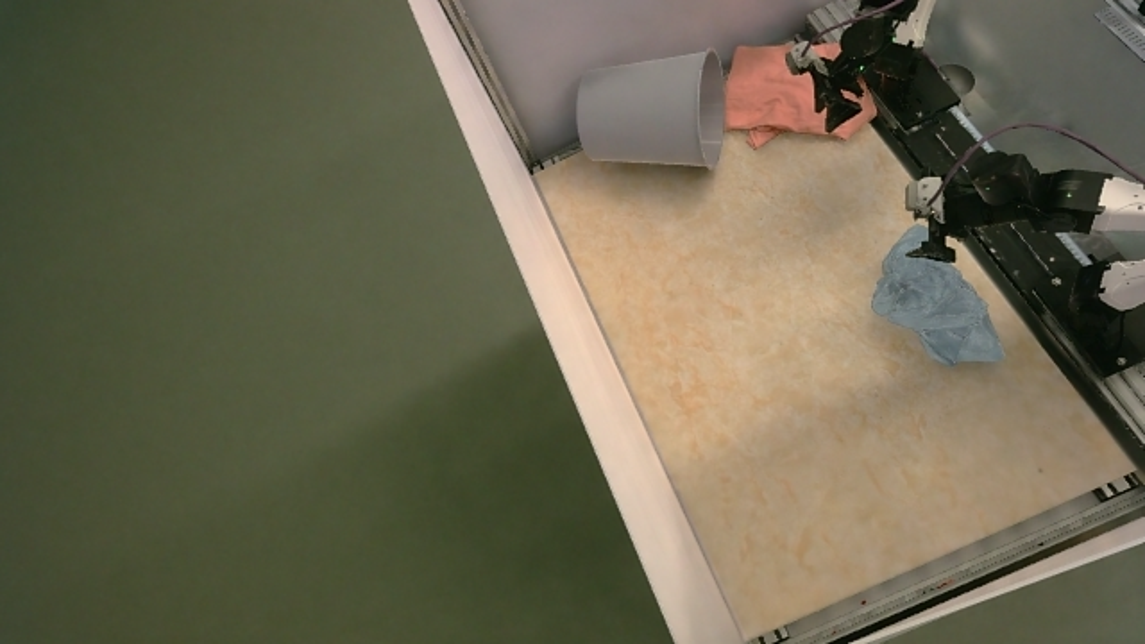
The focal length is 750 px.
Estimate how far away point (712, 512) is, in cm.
138.7
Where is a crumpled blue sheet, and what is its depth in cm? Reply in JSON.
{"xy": [924, 299], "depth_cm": 136.9}
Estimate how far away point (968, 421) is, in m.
1.338
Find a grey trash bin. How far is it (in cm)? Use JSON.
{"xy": [646, 111], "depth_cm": 154.0}
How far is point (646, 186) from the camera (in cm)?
170.6
